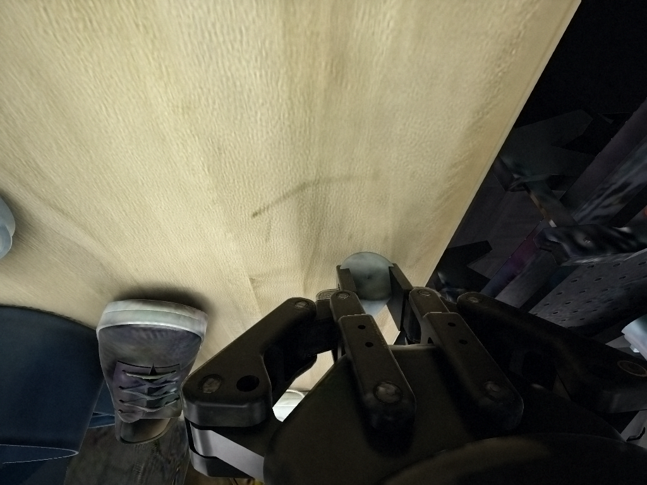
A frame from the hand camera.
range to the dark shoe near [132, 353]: 9.1 in
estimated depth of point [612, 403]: 3.1 in
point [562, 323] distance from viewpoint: 15.1 in
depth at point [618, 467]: 1.4 in
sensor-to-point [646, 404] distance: 3.1 in
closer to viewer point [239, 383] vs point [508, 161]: point [239, 383]
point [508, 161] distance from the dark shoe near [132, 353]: 14.0 in
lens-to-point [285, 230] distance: 7.6 in
